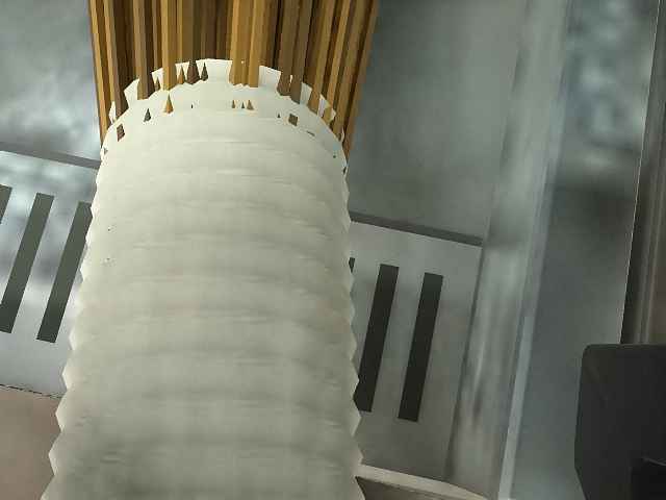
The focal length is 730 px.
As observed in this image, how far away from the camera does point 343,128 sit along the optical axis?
0.459 feet

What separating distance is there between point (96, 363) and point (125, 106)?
4.8cm

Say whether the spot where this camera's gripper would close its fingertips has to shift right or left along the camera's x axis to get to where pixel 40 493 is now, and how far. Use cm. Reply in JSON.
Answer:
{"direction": "left", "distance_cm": 4.0}

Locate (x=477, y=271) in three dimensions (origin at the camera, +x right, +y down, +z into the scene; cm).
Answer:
(3.9, 0.6, 19.9)

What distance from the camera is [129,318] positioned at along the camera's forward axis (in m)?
0.10

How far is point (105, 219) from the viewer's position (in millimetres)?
114

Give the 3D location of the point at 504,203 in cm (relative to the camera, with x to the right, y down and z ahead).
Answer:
(4.3, -1.2, 18.6)

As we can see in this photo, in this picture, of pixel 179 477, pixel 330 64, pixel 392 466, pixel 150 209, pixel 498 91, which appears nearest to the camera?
pixel 179 477

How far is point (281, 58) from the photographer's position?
0.12 m

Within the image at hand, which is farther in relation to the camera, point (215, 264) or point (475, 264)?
point (475, 264)

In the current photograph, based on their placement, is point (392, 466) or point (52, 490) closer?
point (52, 490)

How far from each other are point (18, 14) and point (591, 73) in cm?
16.9

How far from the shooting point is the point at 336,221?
0.12 metres

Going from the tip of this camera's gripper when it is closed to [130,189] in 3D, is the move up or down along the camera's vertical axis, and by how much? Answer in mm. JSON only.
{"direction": "up", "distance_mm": 26}

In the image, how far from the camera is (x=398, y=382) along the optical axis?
0.19m

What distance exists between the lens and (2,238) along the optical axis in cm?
20.3

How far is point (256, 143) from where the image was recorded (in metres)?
0.11

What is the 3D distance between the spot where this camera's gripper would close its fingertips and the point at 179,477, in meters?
0.01

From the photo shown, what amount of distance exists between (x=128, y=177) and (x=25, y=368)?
0.339ft

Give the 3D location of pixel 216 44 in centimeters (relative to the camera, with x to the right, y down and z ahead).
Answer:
(-2.0, -3.5, 12.4)

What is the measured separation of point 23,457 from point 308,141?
7.7 cm

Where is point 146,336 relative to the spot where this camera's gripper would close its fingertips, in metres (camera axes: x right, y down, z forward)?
(-0.012, -0.005, 0.016)

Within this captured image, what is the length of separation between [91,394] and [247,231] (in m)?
0.03

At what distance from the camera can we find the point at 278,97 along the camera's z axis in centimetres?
12.0

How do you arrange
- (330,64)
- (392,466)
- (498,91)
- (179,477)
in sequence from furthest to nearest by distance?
1. (498,91)
2. (392,466)
3. (330,64)
4. (179,477)

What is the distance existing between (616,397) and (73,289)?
0.16m

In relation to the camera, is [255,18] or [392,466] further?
[392,466]
